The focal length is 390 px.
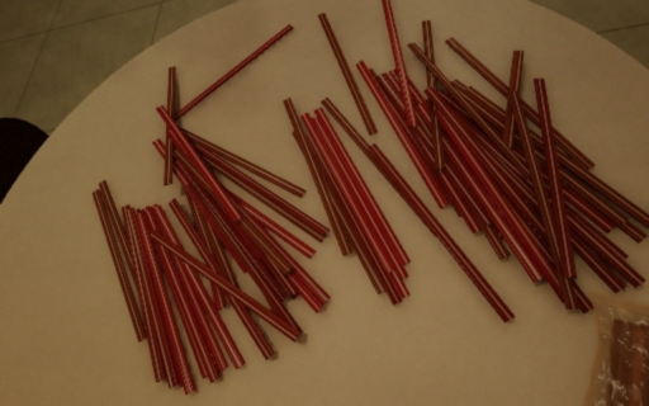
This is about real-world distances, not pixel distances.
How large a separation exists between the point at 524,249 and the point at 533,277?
1.4 cm

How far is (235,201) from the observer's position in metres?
0.257

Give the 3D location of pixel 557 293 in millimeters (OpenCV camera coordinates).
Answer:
(113, 44, 189)

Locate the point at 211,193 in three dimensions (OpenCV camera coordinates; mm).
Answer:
(-74, -6, 257)

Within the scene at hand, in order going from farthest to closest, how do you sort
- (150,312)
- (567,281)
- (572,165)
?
(150,312), (572,165), (567,281)

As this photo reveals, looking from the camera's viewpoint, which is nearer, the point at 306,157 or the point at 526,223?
the point at 526,223

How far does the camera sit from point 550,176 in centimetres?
21.1

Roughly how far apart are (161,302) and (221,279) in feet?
0.140

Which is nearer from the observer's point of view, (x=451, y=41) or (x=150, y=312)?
(x=150, y=312)

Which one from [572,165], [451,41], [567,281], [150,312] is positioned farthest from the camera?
[451,41]

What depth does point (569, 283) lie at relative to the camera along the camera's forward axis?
187mm

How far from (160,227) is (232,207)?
0.198 ft

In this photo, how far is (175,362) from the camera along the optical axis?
225mm

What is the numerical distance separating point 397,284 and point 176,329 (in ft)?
0.434

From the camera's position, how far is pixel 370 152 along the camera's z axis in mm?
250

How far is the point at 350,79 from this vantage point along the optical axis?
11.03 inches

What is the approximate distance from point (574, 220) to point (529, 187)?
27 mm

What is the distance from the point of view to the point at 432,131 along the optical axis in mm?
240

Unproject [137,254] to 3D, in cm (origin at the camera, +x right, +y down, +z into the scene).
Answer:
(-12.4, 3.4, 26.0)

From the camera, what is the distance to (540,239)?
20.2 cm

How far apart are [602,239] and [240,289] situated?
0.635 feet

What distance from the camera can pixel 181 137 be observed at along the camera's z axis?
281mm

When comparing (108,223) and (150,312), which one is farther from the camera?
(108,223)
